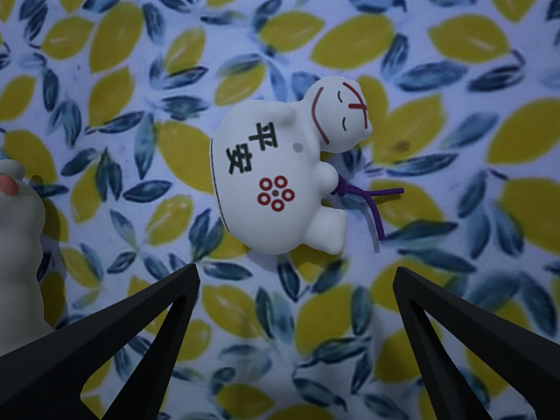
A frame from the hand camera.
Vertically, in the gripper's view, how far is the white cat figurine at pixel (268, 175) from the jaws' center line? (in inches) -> up: 1.5 in
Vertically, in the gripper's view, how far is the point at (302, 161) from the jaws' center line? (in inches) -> up: 1.7 in
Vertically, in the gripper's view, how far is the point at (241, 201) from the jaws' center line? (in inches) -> up: 0.9 in
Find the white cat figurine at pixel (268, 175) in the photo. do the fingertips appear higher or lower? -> lower
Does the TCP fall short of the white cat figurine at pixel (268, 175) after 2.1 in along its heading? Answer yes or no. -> no
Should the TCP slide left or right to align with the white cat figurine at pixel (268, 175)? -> left
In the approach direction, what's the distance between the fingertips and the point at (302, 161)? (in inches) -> 2.0 in
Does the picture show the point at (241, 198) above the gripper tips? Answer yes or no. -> yes
